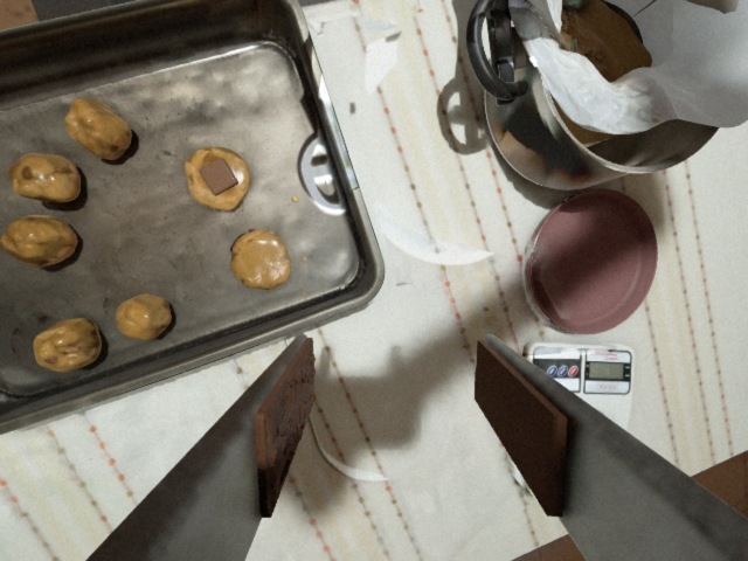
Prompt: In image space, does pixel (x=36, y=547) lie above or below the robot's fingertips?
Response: below

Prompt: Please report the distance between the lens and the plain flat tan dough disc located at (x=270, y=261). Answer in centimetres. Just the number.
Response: 29.6

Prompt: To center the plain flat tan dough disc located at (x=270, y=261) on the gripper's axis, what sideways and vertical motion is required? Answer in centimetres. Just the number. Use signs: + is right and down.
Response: (-11.8, -2.5)

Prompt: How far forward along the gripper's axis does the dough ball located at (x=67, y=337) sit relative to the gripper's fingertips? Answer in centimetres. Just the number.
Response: 14.3

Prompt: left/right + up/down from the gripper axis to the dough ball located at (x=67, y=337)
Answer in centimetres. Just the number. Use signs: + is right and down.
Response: (-28.9, 4.0)

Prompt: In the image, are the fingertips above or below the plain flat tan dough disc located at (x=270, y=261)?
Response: below

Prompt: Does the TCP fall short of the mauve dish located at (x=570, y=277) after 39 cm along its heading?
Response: no

